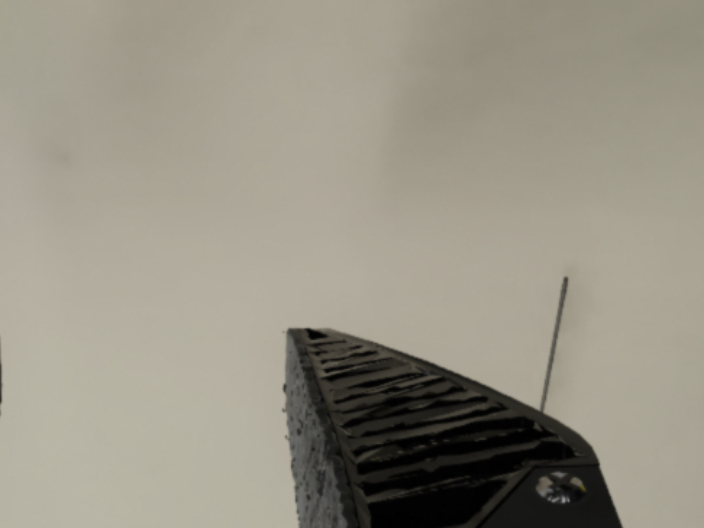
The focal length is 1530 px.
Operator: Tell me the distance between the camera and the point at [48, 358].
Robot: 25.7cm
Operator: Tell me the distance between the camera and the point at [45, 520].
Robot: 28.8cm
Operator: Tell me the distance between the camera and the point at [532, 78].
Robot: 21.8cm
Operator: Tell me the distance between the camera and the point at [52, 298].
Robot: 24.8cm
